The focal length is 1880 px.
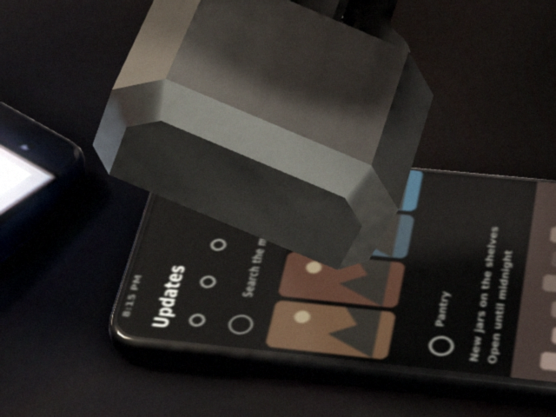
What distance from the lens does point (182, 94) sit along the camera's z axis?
1.199 feet

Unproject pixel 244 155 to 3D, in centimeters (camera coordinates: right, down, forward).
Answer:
(-0.7, -1.0, 36.7)

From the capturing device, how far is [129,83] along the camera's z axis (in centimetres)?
37.0

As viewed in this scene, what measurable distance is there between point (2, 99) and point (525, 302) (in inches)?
7.20

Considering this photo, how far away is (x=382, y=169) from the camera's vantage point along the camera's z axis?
371 mm

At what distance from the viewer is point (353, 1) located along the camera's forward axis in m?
0.41

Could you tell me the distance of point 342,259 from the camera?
1.254 ft

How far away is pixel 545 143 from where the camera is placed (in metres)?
0.56

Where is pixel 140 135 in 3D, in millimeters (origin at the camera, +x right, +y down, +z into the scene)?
(-27, -14, 371)

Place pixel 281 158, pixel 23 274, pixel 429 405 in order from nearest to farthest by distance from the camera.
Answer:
pixel 281 158 → pixel 429 405 → pixel 23 274

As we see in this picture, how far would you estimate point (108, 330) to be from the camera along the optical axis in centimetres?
52.2

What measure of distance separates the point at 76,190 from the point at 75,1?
9.1 cm

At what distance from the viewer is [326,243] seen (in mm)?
380

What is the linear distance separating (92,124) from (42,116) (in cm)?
1.7

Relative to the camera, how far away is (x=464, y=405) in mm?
496

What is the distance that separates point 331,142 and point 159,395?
15.7 cm

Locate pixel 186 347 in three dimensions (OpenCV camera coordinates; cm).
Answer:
(-2.5, 3.7, 50.5)

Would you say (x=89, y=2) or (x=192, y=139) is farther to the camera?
(x=89, y=2)

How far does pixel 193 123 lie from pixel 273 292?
0.507ft

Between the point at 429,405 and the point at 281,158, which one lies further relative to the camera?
the point at 429,405

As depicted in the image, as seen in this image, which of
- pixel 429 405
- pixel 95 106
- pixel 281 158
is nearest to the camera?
pixel 281 158

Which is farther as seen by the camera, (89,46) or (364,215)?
(89,46)
